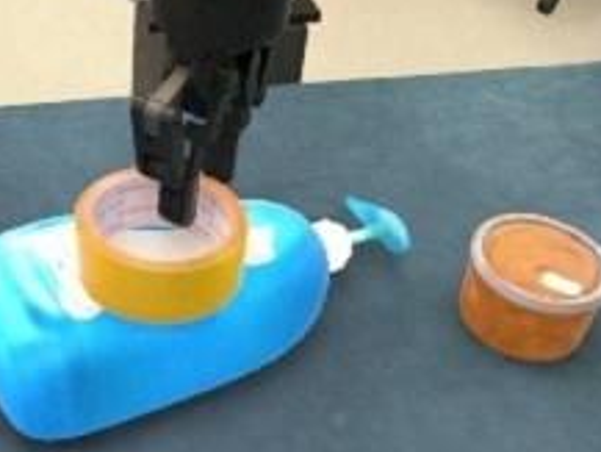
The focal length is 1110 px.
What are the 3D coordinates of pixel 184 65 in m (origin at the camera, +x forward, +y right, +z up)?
(0.571, -0.061, 0.084)

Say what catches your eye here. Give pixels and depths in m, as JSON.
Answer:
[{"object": "orange container", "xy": [477, 311], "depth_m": 0.741}, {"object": "blue pump bottle", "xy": [54, 372], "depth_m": 0.592}, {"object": "tape roll", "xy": [156, 303], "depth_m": 0.607}]

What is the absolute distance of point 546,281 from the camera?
72.2cm

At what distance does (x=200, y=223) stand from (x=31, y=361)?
0.457ft

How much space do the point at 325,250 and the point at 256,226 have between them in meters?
0.048

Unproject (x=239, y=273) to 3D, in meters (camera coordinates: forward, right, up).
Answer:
(0.634, -0.035, -0.027)

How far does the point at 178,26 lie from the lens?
0.559m

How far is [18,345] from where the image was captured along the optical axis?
1.956 feet

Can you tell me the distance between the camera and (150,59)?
1.093 meters

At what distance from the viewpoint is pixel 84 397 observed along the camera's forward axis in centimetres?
60.5

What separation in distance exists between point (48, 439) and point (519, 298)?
0.985ft

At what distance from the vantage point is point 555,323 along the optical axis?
0.712 meters

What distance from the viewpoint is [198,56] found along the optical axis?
0.566 m

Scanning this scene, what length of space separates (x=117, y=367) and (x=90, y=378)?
0.017m

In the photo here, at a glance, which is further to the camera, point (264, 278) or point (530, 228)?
point (530, 228)

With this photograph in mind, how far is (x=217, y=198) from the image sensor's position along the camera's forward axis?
652 mm

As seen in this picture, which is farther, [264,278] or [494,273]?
[494,273]
